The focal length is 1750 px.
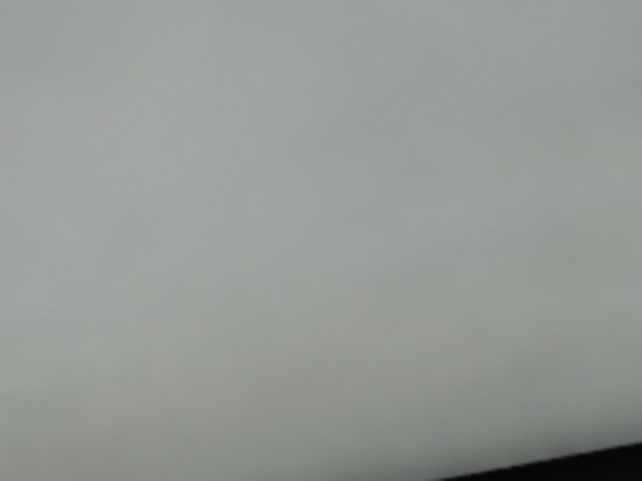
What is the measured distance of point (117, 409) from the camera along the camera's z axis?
22.3cm

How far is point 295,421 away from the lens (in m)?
0.23

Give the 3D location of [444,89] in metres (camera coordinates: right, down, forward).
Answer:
(0.013, -0.016, 0.188)

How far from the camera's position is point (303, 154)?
192mm

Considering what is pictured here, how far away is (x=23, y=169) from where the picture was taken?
18.6cm

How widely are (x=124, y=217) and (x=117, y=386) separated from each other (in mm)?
32

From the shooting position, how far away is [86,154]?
186 mm

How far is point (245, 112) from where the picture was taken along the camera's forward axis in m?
0.18

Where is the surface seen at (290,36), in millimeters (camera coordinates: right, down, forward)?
(-3, -21, 178)

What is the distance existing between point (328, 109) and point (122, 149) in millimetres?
22

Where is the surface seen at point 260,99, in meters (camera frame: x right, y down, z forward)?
(-0.006, -0.015, 0.184)

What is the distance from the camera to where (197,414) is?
0.23m

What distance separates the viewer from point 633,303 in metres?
0.23

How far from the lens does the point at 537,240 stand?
0.21 m
